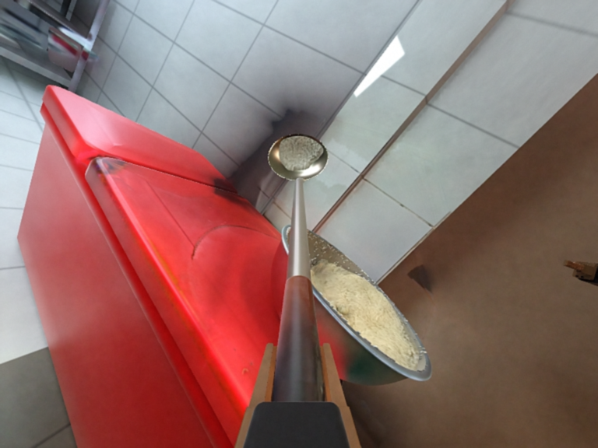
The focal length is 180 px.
The large steel bowl at x=357, y=355 and pixel x=342, y=359: distance? I need it in inches. 0.9 inches
Find the depth of the large steel bowl at x=357, y=355. I need it in inches. 8.6 inches
What's the length of the vector from pixel x=170, y=358 to the long ladle at x=303, y=371? I need it in inches. 10.1 inches
